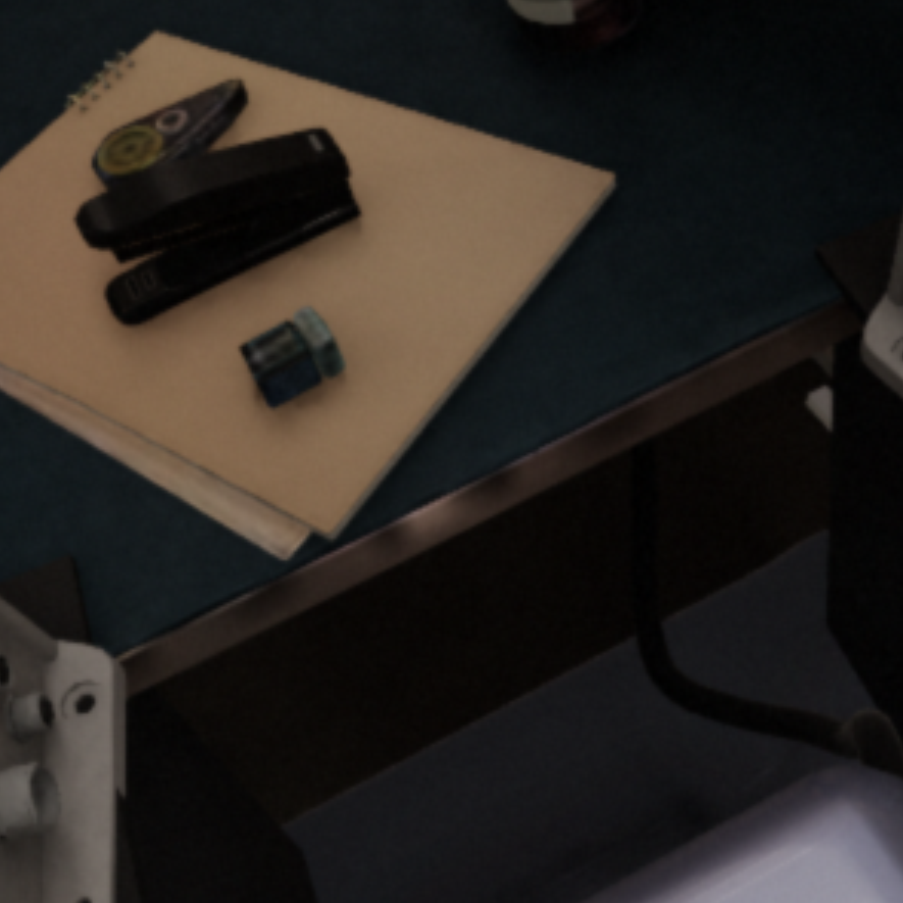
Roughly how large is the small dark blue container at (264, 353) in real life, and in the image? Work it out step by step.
Actual span ≈ 2.9 cm
Opposite edges: (264, 334), (297, 394)
Apparent span = √((297 − 264)² + (394 − 334)²) = 68 px
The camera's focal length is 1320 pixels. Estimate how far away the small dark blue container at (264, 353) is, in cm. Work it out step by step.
Distance from the camera = focal length × actual span / apparent span = 1320 × 2.9 / 68 = 56.3 cm
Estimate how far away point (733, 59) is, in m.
0.63
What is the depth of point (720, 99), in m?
0.62
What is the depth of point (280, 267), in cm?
60.0
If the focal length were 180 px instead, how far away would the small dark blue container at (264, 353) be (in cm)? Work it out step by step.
Distance from the camera = focal length × actual span / apparent span = 180 × 2.9 / 68 = 7.7 cm
